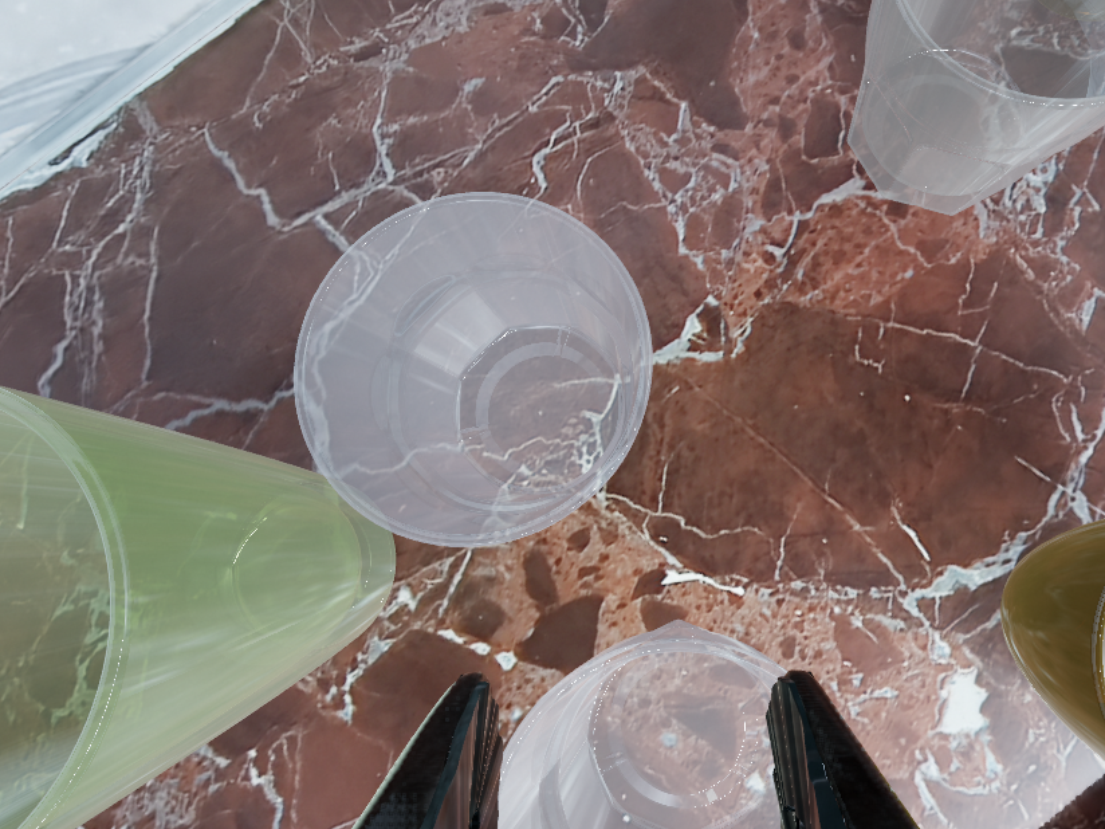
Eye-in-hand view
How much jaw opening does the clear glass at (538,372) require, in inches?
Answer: 3.3 inches
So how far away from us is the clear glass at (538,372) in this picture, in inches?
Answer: 9.9 inches
